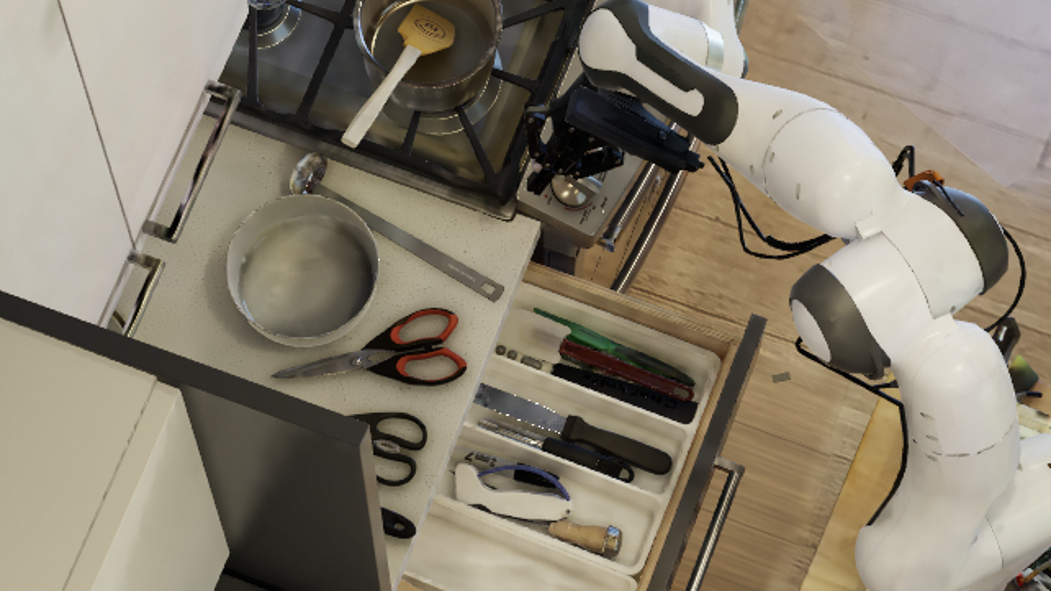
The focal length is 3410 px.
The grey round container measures 0.2 metres across.
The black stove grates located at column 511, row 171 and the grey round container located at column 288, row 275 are 0.3 metres apart.
